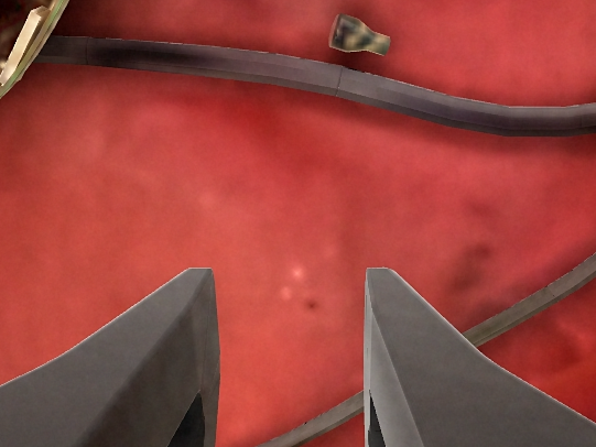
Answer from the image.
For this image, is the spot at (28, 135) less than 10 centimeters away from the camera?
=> nope
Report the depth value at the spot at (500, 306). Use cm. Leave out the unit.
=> 17.7
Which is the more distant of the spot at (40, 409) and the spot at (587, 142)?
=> spot at (587, 142)
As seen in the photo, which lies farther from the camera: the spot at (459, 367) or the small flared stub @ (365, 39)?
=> small flared stub @ (365, 39)
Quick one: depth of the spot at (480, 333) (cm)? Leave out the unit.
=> 17.4
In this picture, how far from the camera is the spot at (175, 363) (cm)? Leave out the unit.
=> 8.3
